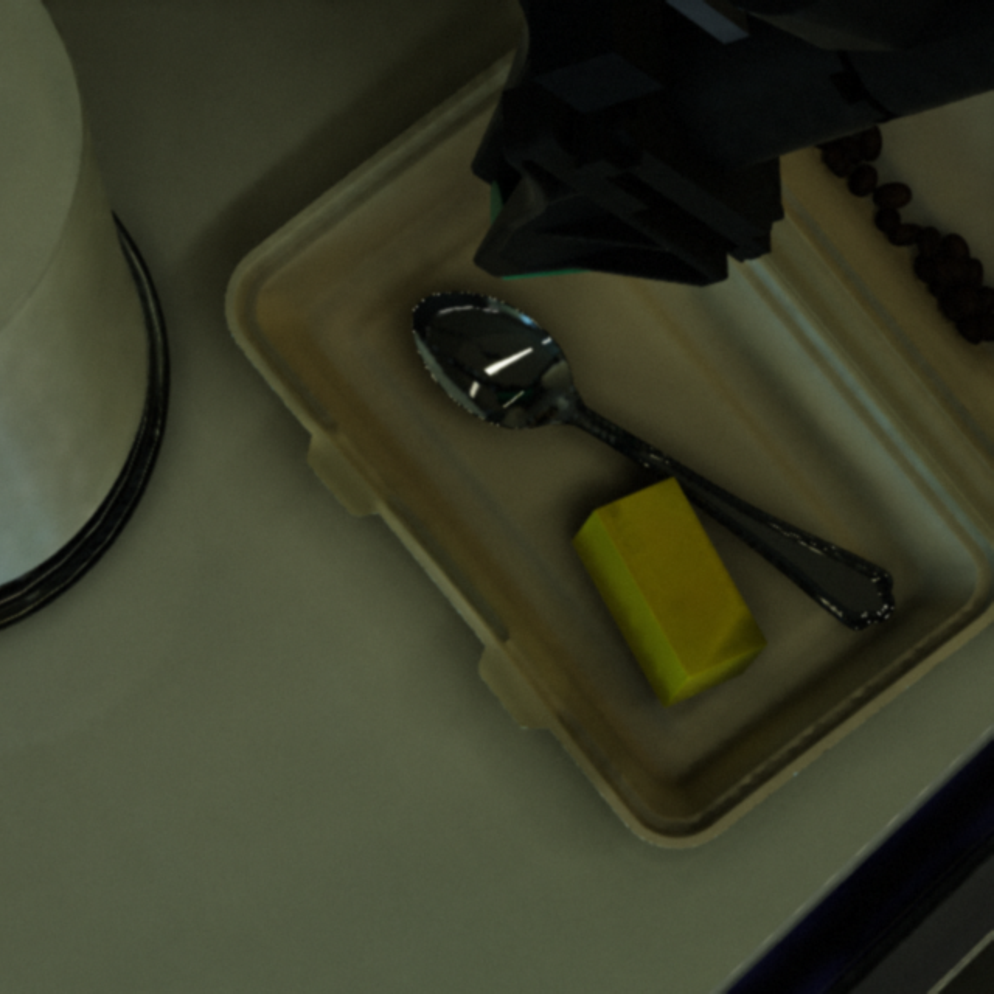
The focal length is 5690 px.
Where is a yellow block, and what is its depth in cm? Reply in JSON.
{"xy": [702, 601], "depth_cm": 169.5}
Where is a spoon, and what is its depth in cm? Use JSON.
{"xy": [471, 330], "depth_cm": 172.8}
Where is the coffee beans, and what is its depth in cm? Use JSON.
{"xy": [962, 312], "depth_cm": 172.9}
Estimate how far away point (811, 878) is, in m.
1.710
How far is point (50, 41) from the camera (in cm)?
143.7
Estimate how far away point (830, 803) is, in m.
1.714
